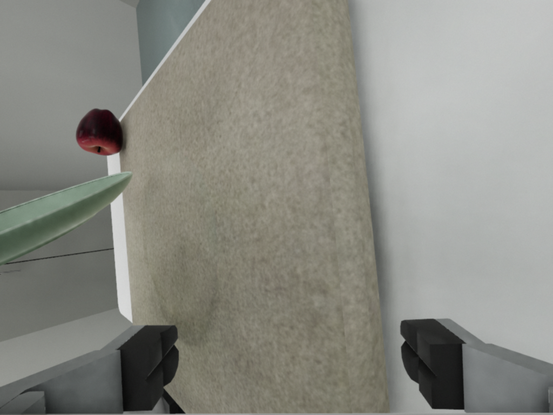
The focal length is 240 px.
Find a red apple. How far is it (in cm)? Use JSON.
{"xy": [92, 137], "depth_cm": 38.8}
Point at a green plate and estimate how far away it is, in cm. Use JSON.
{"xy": [72, 204], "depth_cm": 13.9}
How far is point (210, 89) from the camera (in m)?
0.226
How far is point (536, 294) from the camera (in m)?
0.122
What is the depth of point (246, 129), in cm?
19.3
